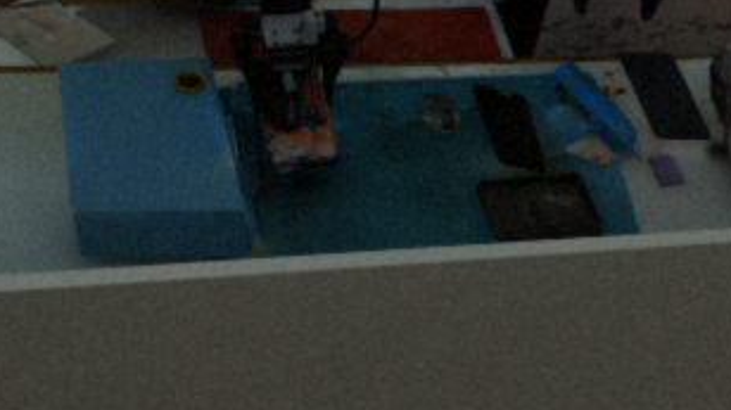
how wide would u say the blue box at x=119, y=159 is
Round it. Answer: 17 cm
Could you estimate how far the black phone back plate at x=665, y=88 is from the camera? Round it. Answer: 158 cm
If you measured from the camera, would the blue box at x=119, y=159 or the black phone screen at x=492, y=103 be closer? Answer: the blue box
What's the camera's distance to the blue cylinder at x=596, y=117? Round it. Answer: 148 cm
